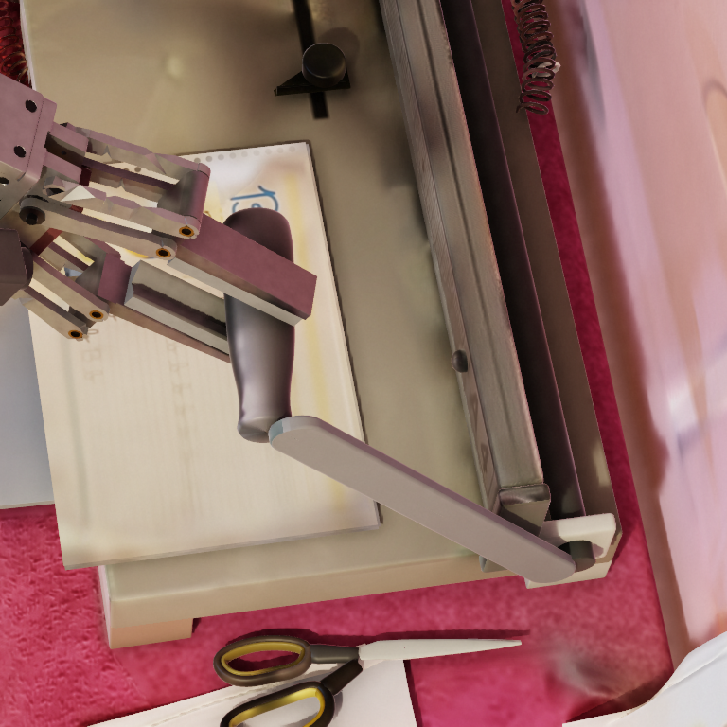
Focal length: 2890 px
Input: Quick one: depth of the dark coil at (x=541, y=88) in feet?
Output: 4.8 ft
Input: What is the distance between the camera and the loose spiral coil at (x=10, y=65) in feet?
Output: 5.0 ft
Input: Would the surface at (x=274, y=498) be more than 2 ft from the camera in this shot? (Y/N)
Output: Y
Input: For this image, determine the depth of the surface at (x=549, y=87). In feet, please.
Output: 4.8 ft
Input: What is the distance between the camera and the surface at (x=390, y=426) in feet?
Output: 4.5 ft
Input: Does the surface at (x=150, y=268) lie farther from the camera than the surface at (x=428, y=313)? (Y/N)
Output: N
